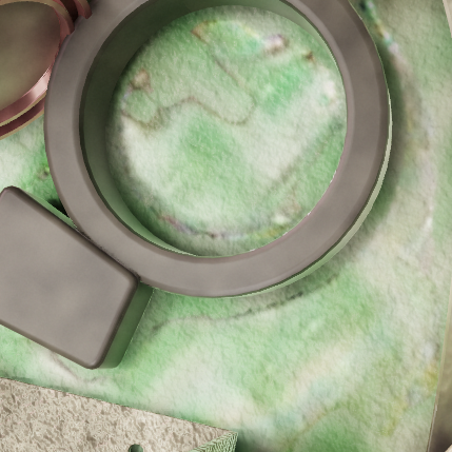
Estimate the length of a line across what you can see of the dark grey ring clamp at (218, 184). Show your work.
Actual span ≈ 10.6 cm
Edges: (44, 112), (350, 239)
Apparent span = √((350 − 44)² + (239 − 112)²) = 331 px
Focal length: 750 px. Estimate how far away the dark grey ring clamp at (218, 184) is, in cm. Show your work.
Depth = focal length × actual span / apparent span = 750 × 10.6 / 331 = 24.0 cm
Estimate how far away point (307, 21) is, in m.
0.229
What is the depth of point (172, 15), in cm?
24.7
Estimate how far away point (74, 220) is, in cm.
23.7
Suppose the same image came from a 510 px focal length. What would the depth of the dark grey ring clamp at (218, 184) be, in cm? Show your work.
Depth = focal length × actual span / apparent span = 510 × 10.6 / 331 = 16.3 cm
